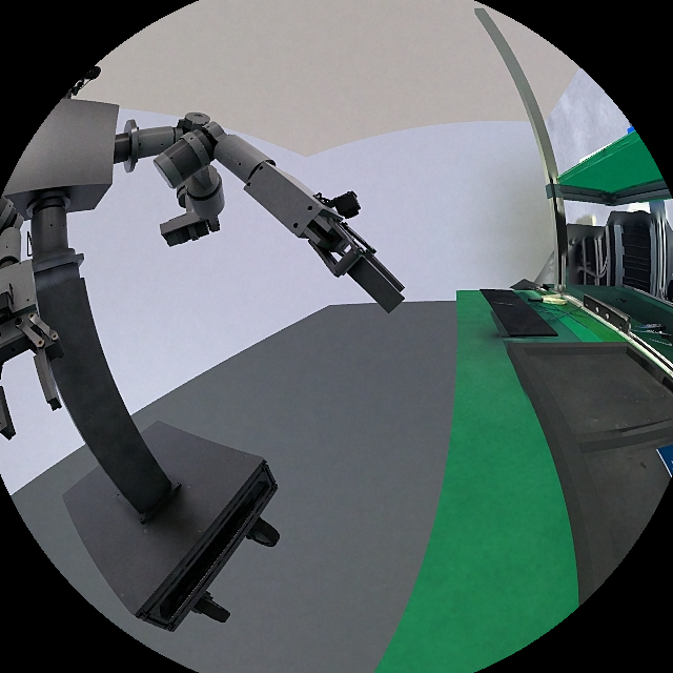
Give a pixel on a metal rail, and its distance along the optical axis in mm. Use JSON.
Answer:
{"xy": [611, 315], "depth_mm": 277}

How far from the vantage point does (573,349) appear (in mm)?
221

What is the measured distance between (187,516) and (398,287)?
66.5 centimetres

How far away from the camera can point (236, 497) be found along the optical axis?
0.495 m

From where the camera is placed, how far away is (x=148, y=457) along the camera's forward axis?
1.476ft

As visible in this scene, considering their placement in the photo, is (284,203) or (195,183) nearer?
(284,203)

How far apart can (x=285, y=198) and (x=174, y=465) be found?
0.791m

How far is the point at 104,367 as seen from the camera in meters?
0.377

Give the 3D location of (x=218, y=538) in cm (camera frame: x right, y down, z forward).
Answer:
(-32.0, 54.7, 46.7)

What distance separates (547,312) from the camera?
398 millimetres

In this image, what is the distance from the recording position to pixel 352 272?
0.780 ft

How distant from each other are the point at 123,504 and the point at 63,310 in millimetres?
527

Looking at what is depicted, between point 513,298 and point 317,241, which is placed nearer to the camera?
point 317,241

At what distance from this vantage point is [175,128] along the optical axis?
445 millimetres

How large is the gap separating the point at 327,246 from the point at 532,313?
1.401 ft

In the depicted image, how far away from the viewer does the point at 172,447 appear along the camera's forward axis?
67.3cm

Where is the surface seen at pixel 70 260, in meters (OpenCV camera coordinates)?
(-0.543, -0.156, 0.286)

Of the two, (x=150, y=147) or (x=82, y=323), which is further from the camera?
(x=150, y=147)
